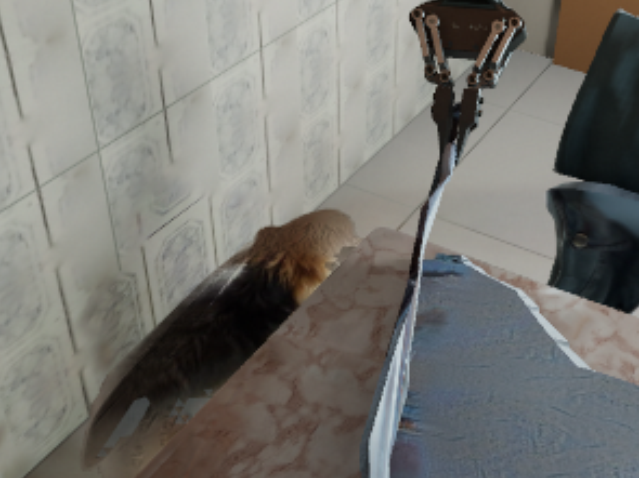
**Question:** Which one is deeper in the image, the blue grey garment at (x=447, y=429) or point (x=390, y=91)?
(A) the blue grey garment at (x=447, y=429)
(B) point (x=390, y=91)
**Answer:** (B) point (x=390, y=91)

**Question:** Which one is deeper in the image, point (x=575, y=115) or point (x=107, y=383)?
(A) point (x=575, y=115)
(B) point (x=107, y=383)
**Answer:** (B) point (x=107, y=383)

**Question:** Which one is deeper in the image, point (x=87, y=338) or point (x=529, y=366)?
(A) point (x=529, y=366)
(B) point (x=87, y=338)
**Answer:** (B) point (x=87, y=338)

